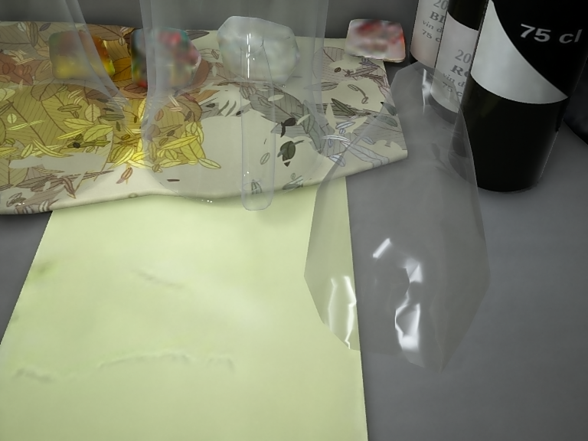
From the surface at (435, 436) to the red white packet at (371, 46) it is 39 cm.
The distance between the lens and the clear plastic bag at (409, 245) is 41 cm.
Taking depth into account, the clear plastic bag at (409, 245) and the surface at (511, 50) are 15 cm apart.
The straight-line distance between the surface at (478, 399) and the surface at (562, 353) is 7 cm.
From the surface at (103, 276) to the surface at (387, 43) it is 36 cm.
